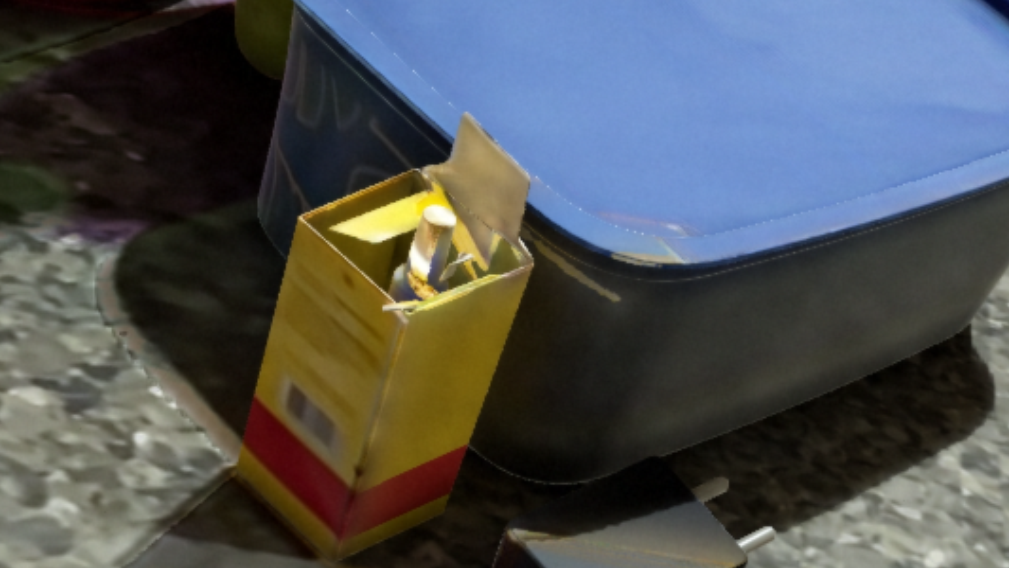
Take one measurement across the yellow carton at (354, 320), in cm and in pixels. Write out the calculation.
True size ≈ 5.2 cm
Opposite edges: (279, 293), (493, 371)
Apparent size = √((493 - 279)² + (371 - 293)²) = 228 px
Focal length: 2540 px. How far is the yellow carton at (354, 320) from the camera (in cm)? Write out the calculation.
Depth = focal length × true size / apparent size = 2540 × 5.2 / 228 = 57.9 cm
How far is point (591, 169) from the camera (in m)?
0.59
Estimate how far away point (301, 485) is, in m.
0.58
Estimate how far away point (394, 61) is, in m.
0.59
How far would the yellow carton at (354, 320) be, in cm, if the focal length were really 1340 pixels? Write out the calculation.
Depth = focal length × true size / apparent size = 1340 × 5.2 / 228 = 30.6 cm
